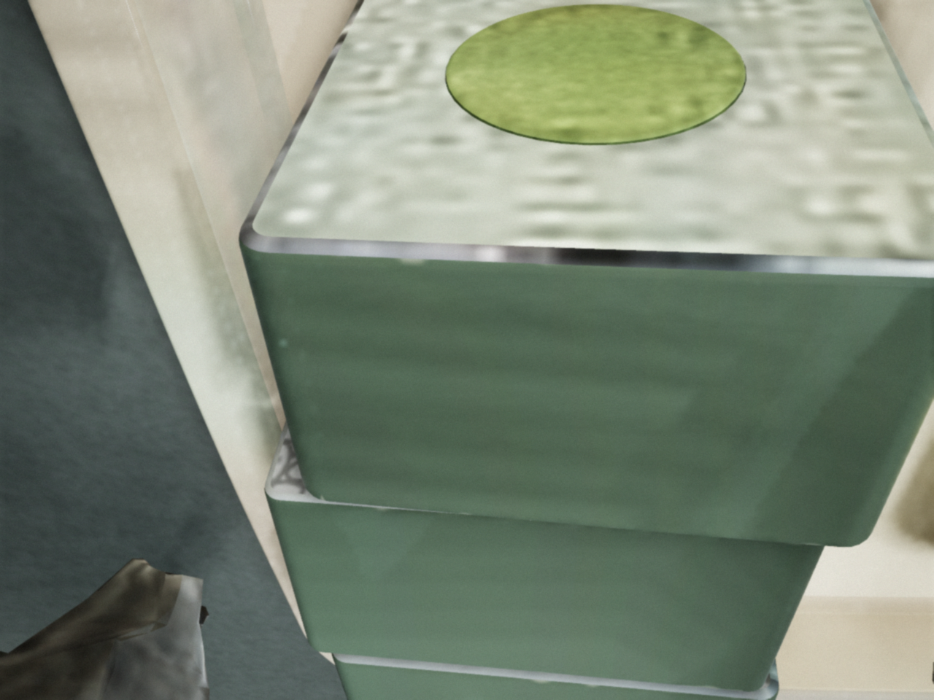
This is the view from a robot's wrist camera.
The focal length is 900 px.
Right or left: which way to slide the gripper toward the spot at pixel (221, 172)? Return JSON.
Answer:
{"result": "left"}
Is the tool tip left of the spot at pixel (44, 271)? Return JSON.
Answer:
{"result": false}
Verify: TCP axis passes within 0.6 in of the spot at pixel (212, 285). Return JSON.
Answer:
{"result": false}
For the hand to aim right at the spot at pixel (221, 172), up or down according to its camera? Return JSON.
Answer:
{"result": "up"}
if the hand moves 0.63 in straight ahead, does it still fall short of the spot at pixel (44, 271)
Return JSON.
Answer:
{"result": true}
